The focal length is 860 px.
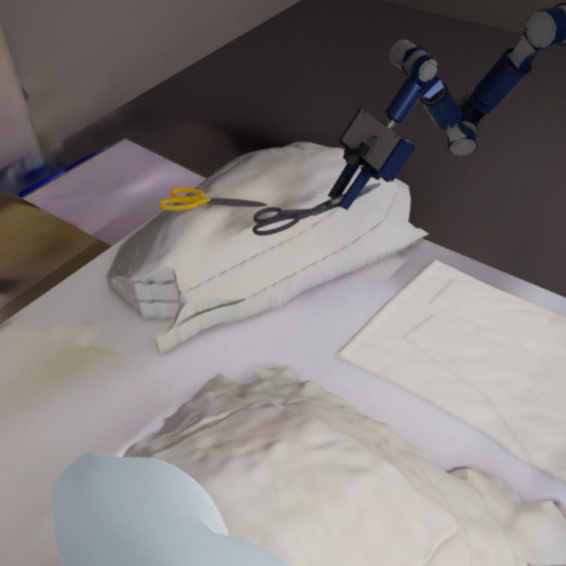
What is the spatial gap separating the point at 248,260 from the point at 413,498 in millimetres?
729

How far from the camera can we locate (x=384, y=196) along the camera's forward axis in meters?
2.06

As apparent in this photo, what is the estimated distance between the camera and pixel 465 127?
1.88 metres

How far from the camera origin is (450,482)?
141.7 cm

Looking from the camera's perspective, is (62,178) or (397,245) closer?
(397,245)

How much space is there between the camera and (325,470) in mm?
1303

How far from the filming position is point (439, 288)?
189.7cm

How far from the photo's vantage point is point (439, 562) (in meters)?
1.25

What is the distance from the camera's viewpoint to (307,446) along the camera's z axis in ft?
4.41

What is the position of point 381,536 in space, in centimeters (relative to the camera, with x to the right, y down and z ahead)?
(14.2, 36.4, 123.0)

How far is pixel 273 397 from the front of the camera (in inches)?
61.57

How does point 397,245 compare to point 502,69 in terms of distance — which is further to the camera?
point 397,245

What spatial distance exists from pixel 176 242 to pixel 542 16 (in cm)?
86.3

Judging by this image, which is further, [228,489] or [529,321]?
[529,321]

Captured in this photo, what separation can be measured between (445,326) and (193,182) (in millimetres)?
1026

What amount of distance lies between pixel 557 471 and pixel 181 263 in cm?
84.7

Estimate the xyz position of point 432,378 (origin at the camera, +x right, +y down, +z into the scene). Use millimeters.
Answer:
(297, 191, 1701)
